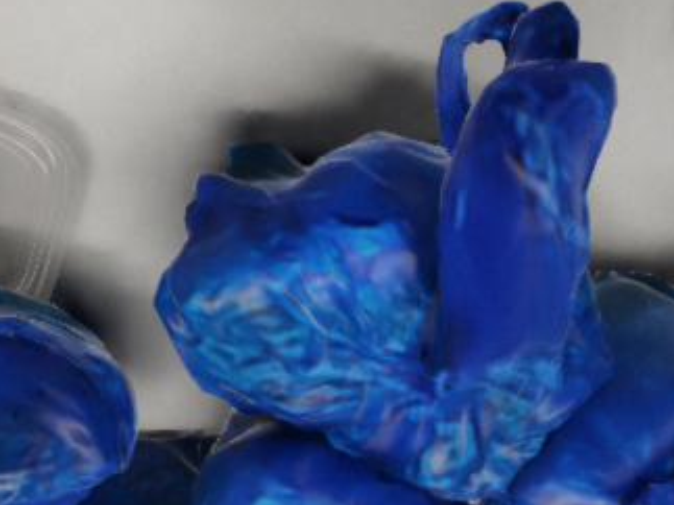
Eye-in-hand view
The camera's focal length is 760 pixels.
### For this image, determine the depth of the blue bag at (447, 278). (Unit: mm)
around 206 millimeters

### Calculate the distance from the blue bag at (447, 278) to the surface at (253, 322). (Unit: mm)
around 78 millimeters

### How far are the surface at (255, 11) and the surface at (188, 109) from each other? (Unit: mm)
around 49 millimeters

### From this vantage point, how far off is the surface at (253, 322)? (Unit: mm)
around 255 millimeters

### Find the distance between the surface at (410, 46) and the surface at (82, 57). (Unit: mm)
around 131 millimeters

### which is nearer, the surface at (410, 46) or the surface at (255, 218)
the surface at (255, 218)

### what depth is the surface at (506, 476) at
(Unit: mm)
around 310 millimeters

### Depth of the surface at (188, 109) from the viewer? (Unit: mm)
around 297 millimeters

